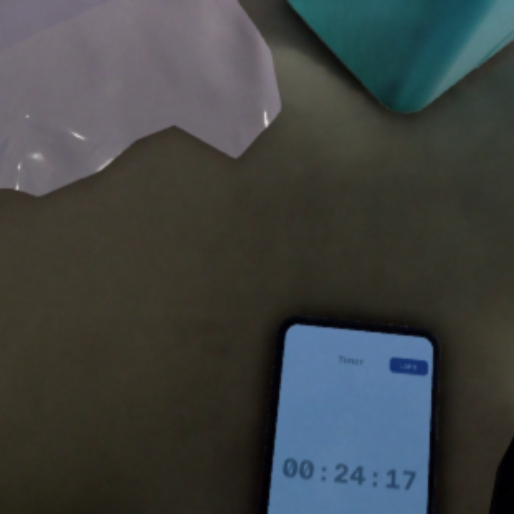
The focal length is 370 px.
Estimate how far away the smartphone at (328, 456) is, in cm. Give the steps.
Physical span ≈ 7.8 cm
Edges: (264, 454), (436, 460)
Span in the image = √((436 − 264)² + (460 − 454)²) = 172 px
Distance from the camera = focal length × physical span / span in the image = 370 × 7.8 / 172 = 16.8 cm
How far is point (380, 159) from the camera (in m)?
0.200
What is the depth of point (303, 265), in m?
0.191
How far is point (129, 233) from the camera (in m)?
0.193
